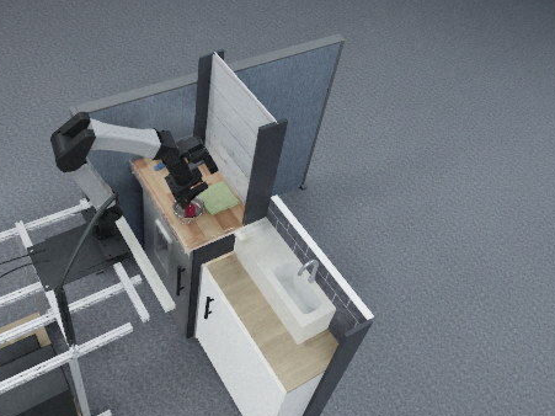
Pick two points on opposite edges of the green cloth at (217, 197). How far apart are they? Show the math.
Actual span ≈ 9.8 cm
Endpoints: (204, 203), (231, 192)
Span in the image = sqrt((231 - 204)^2 + (203 - 192)^2) = 29 px
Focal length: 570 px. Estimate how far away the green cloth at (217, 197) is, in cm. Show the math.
Depth = focal length * actual span / span in the image = 570 * 9.8 / 29 = 192.6 cm
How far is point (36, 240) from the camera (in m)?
2.35
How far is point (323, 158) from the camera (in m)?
2.89
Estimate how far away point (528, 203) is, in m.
2.86
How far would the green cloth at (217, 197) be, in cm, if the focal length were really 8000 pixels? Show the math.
Depth = focal length * actual span / span in the image = 8000 * 9.8 / 29 = 2703.4 cm
